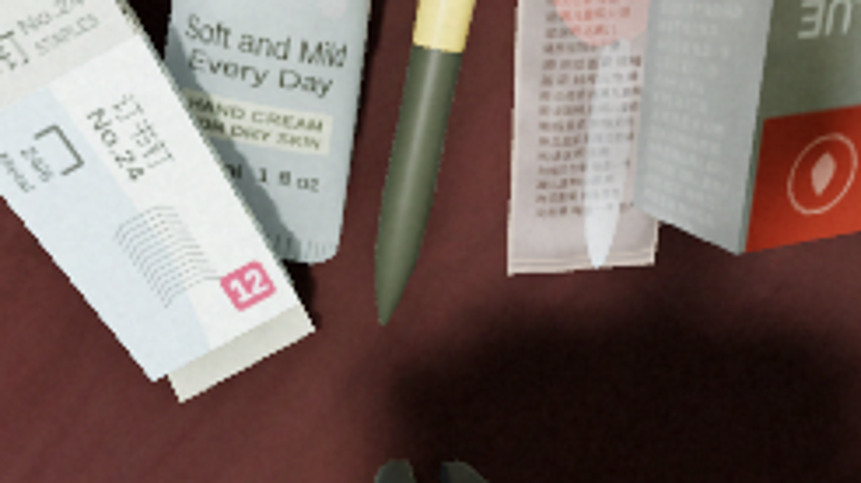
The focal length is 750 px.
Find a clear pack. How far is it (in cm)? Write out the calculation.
Position in the image: (554, 169)
Endpoints: (518, 26), (646, 29)
Size in the image = √((646 − 518)² + (29 − 26)²) = 128 px
Actual size ≈ 2.2 cm
Depth = focal length × actual size ÷ size in the image = 750 × 2.2 ÷ 128 = 12.9 cm
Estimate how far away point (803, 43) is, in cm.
10.7
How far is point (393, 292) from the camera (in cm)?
15.4
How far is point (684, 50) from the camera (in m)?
0.121
